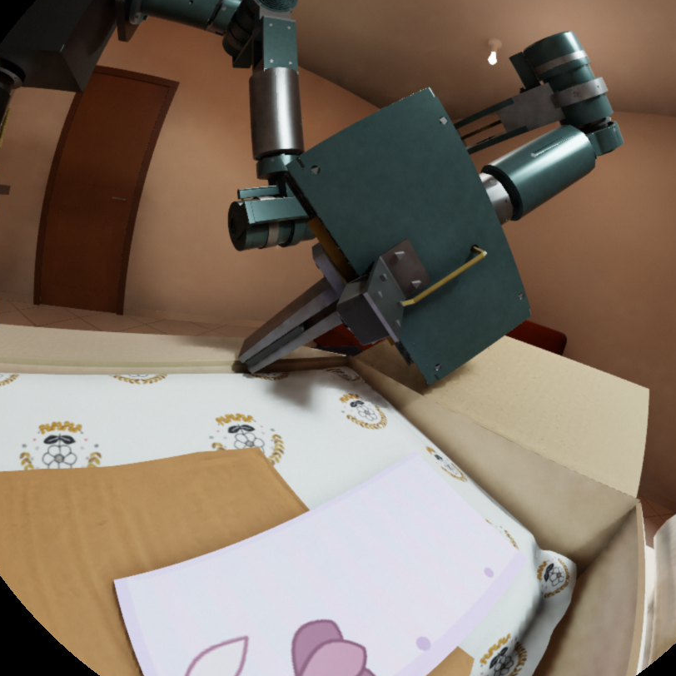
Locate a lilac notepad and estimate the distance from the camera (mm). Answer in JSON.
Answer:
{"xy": [408, 583], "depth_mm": 89}

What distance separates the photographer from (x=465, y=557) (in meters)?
0.105

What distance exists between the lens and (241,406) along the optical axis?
16.1 centimetres

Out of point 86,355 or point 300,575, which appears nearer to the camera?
point 300,575

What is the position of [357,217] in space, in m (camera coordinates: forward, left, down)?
(0.140, -0.009, -0.057)

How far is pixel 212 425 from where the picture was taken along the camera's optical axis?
14.0 cm

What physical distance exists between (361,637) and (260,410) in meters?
0.121

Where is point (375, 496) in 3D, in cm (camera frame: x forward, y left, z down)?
(12.7, -1.5, 7.1)

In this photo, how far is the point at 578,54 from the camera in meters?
0.096

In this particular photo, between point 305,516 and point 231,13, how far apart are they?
0.556 m

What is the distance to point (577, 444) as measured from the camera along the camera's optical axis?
0.140 m

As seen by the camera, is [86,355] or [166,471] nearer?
[166,471]

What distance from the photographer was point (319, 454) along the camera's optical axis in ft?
0.494

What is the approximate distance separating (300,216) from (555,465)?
0.331m

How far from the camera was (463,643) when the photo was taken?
7.5 centimetres

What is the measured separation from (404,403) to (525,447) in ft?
0.293

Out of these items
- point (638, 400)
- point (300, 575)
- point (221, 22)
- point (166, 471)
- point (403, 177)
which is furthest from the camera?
point (221, 22)

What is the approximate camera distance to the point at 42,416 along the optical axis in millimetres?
91
